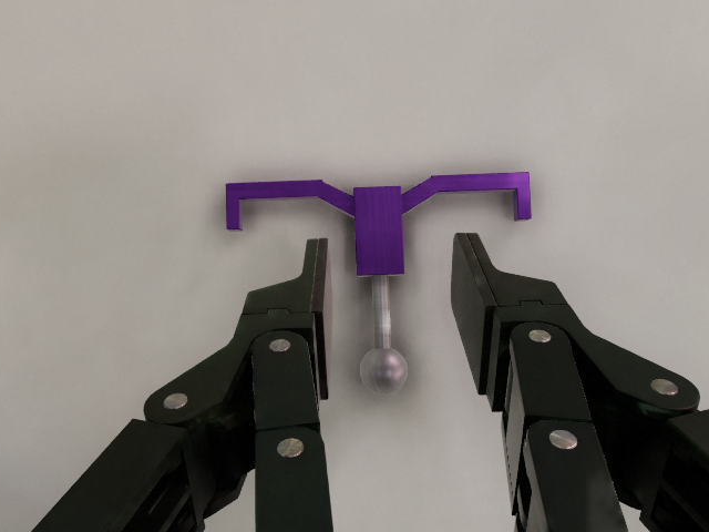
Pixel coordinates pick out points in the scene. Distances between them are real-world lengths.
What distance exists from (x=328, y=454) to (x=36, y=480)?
0.091m

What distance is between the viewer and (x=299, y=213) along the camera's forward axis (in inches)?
7.72

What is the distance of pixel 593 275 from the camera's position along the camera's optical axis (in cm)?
19.7

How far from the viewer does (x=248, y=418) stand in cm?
10.8

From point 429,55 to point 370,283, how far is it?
0.236ft

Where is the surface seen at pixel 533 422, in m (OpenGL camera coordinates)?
(0.028, -0.024, -0.100)

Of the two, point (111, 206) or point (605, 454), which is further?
point (111, 206)

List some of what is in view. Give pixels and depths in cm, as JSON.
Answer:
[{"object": "spreader", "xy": [388, 205], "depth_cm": 18.8}]

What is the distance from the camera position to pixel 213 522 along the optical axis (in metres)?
0.195

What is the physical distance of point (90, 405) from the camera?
0.195m

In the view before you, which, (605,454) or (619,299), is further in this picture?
(619,299)

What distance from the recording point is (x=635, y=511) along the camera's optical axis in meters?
0.196

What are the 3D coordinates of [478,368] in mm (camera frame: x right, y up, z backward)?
(26, -22, -136)

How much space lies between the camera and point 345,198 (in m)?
0.189

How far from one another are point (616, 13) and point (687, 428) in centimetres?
14.6

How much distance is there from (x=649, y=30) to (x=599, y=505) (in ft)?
0.537

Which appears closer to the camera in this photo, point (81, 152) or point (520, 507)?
point (520, 507)

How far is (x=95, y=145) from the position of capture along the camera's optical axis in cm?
19.6
